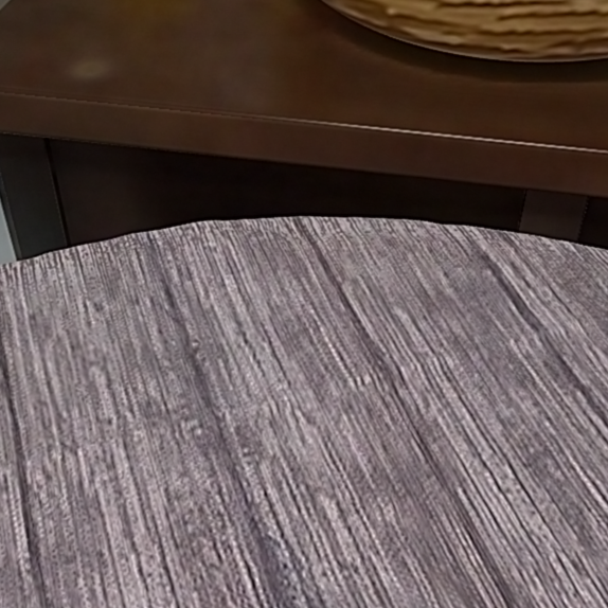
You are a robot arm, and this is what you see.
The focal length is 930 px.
**Question:** Is point <245, 484> nearer than 700 millimeters to the camera or not? Format: JSON
**Answer:** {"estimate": true}

**Question:** Please report the distance between the lens and point <153, 591>. (Unit: mm) Format: JSON
**Answer:** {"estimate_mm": 353}

**Question:** Tell me how far into the scene point <529, 266> sits, measured from the camera. (Unit: mm) Format: JSON
**Answer:** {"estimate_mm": 509}

**Question:** Depth ordering question: point <456, 166> in front of point <494, 487> relative to the camera? Format: JSON
**Answer:** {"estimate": false}

**Question:** If I drew a straight line from point <494, 487> to point <245, 484>, how long would it be? (Unit: mm) Format: JSON
**Answer:** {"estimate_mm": 107}

